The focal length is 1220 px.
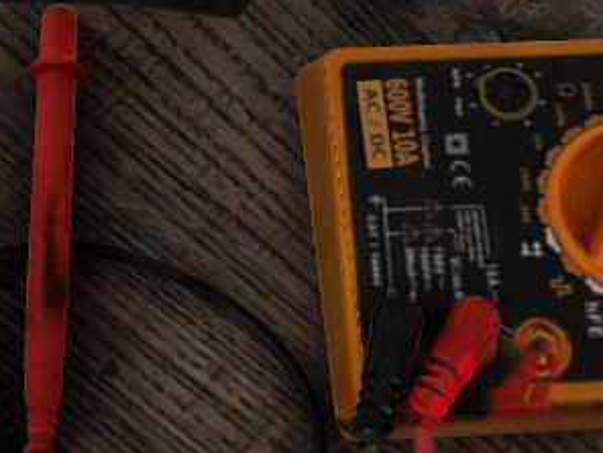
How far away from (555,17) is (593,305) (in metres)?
0.076

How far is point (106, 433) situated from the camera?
0.747 ft

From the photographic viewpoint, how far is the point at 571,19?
0.258 metres

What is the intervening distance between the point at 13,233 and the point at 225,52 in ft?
0.187

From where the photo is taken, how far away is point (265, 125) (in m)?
0.250

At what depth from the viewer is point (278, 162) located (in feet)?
0.811

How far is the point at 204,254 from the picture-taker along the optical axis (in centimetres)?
24.0

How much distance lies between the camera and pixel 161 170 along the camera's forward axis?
0.247 m

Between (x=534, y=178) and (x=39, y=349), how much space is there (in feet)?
0.308

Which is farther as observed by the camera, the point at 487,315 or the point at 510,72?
the point at 510,72

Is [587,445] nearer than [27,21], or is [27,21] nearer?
[587,445]

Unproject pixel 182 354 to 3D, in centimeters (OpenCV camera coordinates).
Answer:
(-2.2, 2.4, 23.3)

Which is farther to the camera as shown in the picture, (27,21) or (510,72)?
(27,21)

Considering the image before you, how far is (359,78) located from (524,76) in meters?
0.031

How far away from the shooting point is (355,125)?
0.224 m

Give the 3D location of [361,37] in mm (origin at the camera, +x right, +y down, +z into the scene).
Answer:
(13, -40, 258)

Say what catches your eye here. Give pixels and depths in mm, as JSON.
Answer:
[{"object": "red multimeter probe", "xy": [47, 280], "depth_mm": 227}]

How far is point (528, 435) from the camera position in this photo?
225mm
